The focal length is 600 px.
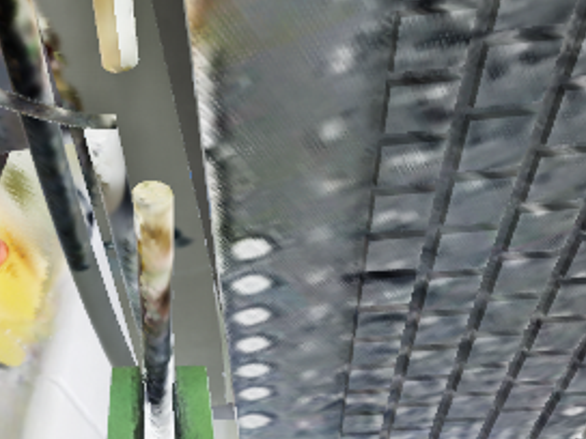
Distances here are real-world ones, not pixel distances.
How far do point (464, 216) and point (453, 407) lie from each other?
10.5 cm

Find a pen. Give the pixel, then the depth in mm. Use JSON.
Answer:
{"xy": [147, 207], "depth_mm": 99}

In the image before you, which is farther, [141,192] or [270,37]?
[270,37]

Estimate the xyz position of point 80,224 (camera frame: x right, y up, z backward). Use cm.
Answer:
(-6.5, -0.2, -17.6)

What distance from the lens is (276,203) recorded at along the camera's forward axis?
6.27 inches

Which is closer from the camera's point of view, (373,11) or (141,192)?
(141,192)

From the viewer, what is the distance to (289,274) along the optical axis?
0.181m

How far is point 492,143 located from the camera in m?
0.153

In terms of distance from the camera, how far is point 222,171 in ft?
0.485

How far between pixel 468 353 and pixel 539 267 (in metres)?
0.045

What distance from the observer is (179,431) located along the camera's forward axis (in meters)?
0.127

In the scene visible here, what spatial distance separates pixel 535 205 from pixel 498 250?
0.71 inches

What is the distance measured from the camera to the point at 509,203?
173 mm

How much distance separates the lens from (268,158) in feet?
0.484

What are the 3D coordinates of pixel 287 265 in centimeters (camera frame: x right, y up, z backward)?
(-0.3, -1.3, -17.8)

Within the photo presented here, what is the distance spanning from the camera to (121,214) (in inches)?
6.84

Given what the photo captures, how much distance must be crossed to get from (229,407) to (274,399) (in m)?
0.070
